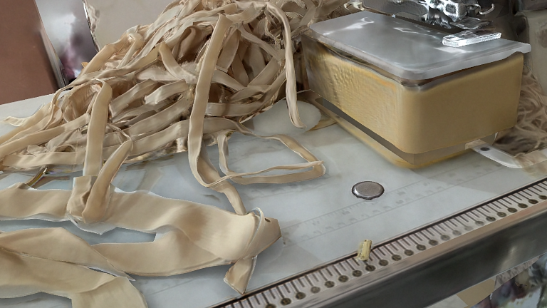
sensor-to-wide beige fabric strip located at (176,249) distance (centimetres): 31.1
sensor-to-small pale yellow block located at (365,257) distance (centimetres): 29.4
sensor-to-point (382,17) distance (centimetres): 48.1
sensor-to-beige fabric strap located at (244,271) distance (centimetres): 28.8
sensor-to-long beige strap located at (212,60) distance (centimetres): 44.8
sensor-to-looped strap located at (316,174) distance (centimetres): 38.8
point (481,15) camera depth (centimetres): 40.9
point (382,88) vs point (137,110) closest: point (382,88)
